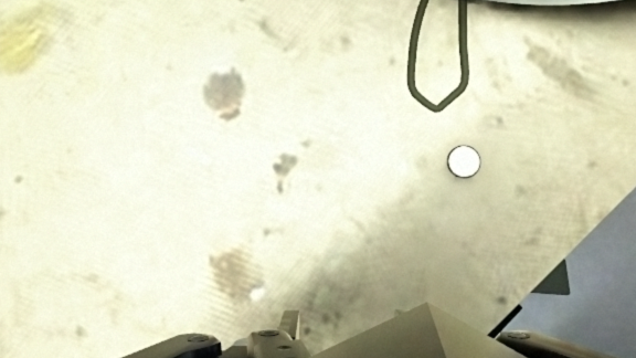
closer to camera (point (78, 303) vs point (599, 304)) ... point (78, 303)
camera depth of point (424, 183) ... 24 cm
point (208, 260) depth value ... 24 cm
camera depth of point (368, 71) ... 25 cm
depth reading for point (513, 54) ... 25 cm
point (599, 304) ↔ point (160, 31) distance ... 117 cm
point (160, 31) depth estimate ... 25 cm
